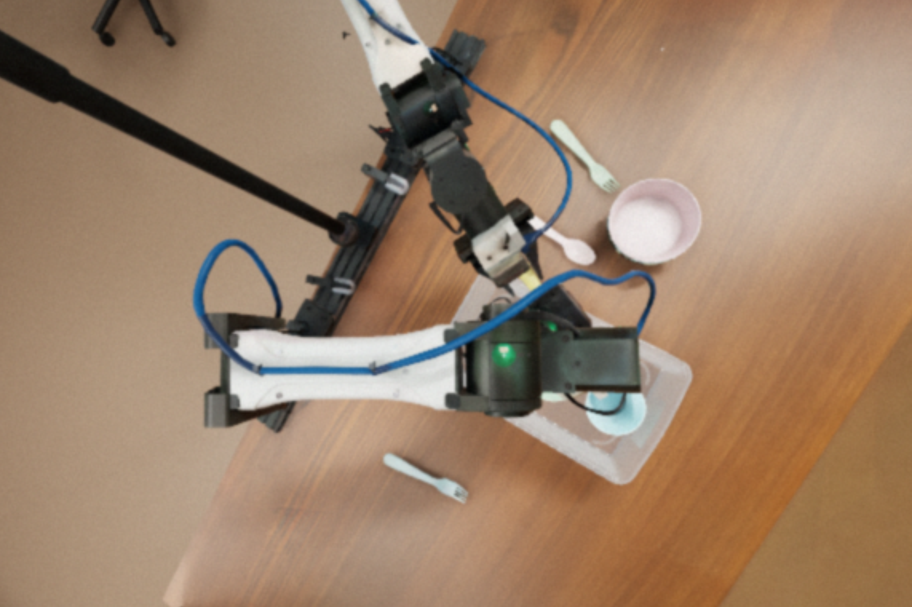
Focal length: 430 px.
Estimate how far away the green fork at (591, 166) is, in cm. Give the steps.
Physical span: about 15.5 cm
Opposite edges: (551, 123), (614, 191)
Apparent span = sqrt((614 - 551)^2 + (191 - 123)^2) = 93 px
Depth = focal length * physical span / apparent span = 430 * 15.5 / 93 = 71.7 cm
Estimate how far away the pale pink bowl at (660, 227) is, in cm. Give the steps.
Physical span: about 11.8 cm
Opposite edges: (654, 179), (654, 261)
Apparent span = 261 - 179 = 82 px
Depth = focal length * physical span / apparent span = 430 * 11.8 / 82 = 61.9 cm
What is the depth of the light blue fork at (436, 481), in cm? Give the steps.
Physical span: about 15.4 cm
Opposite edges: (385, 455), (466, 496)
Apparent span = sqrt((466 - 385)^2 + (496 - 455)^2) = 91 px
Depth = focal length * physical span / apparent span = 430 * 15.4 / 91 = 72.8 cm
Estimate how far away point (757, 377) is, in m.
0.62
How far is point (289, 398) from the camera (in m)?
0.34
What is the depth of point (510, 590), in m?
0.69
